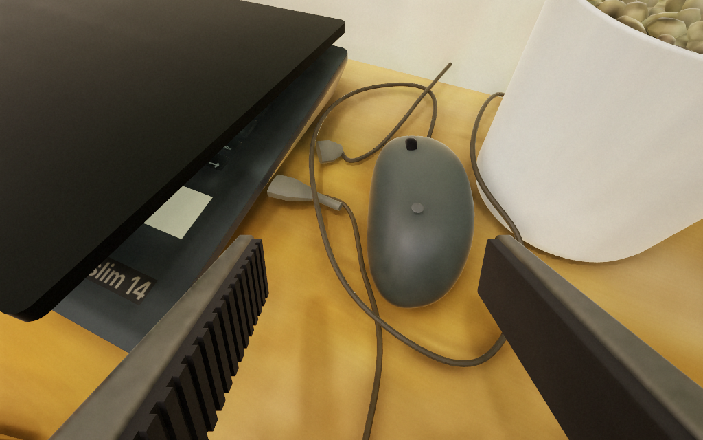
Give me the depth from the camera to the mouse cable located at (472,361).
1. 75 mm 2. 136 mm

2

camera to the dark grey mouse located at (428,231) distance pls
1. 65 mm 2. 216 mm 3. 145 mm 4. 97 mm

3

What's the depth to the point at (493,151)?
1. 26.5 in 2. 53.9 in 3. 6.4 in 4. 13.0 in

3

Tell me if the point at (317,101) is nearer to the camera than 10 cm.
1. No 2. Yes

1

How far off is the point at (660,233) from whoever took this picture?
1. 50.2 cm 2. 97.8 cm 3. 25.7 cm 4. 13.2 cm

4

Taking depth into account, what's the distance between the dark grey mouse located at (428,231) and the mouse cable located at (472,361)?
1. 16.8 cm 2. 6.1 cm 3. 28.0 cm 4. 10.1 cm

2

